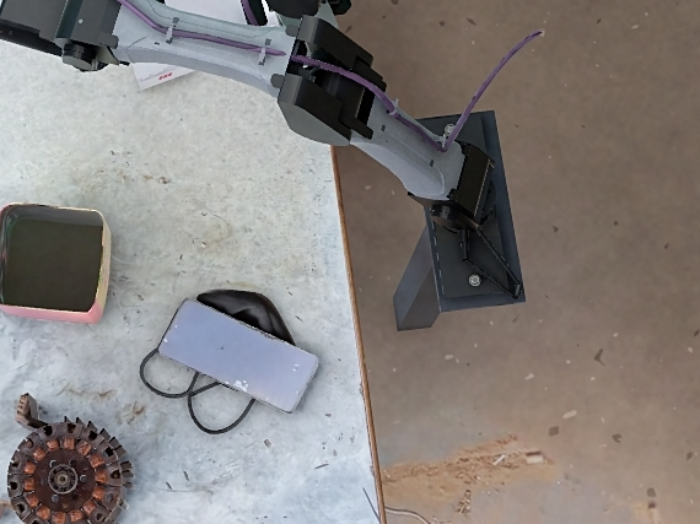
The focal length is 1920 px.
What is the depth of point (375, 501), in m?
2.120
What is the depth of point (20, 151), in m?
2.261
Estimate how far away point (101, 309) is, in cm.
217.8
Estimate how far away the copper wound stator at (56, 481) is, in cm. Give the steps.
Actual size: about 12.3 cm
Opposite edges: (7, 481), (122, 481)
Size in the image = 122 - 7 = 115 px
Distance = focal length * actual size / size in the image = 1920 * 12.3 / 115 = 205.4 cm
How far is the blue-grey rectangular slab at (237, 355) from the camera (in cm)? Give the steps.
Actual size: about 16.9 cm
Opposite edges: (169, 323), (306, 387)
Size in the image = sqrt((306 - 169)^2 + (387 - 323)^2) = 151 px
Distance = focal length * actual size / size in the image = 1920 * 16.9 / 151 = 214.9 cm
